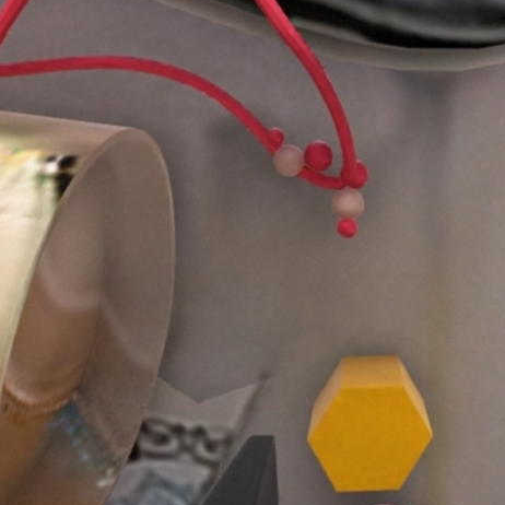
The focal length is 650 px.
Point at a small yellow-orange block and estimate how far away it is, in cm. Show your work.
Location: (380, 446)
Opposite edges: (367, 356), (371, 490)
Size in the image = sqrt((371 - 367)^2 + (490 - 356)^2) = 134 px
True size: about 2.5 cm
Distance from the camera = focal length * true size / size in the image = 650 * 2.5 / 134 = 12.1 cm
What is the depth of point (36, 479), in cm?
11.2
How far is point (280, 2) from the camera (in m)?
0.08
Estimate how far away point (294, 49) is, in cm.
8.2
